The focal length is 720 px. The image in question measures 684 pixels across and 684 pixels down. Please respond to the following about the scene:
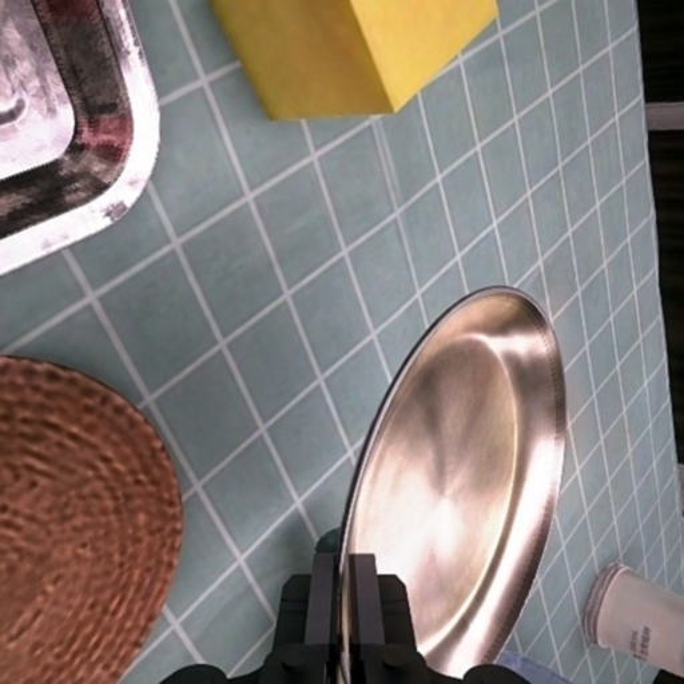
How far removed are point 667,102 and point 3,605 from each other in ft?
3.370

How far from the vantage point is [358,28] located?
22.9cm

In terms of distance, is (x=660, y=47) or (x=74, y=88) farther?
(x=660, y=47)

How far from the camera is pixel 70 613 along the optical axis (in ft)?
0.873

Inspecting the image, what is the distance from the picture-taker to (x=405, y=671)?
0.445ft

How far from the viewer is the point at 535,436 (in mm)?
271

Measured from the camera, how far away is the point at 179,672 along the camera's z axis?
13.5cm

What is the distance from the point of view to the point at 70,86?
0.234 m

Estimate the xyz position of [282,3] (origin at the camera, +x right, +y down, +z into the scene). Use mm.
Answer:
(-20, -114, 242)

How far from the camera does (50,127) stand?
0.233m

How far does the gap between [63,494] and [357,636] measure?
15.0cm

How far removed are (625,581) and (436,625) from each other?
447 millimetres

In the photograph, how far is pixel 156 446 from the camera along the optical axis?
28.0cm

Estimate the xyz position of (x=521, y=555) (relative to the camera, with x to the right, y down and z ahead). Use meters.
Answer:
(0.068, 0.081, 0.272)

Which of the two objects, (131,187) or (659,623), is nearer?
(131,187)

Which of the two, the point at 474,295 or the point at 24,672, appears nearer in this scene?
the point at 474,295

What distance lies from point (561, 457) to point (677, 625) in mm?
396

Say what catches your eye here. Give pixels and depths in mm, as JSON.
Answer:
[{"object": "white paper cup", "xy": [627, 608], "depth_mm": 598}]
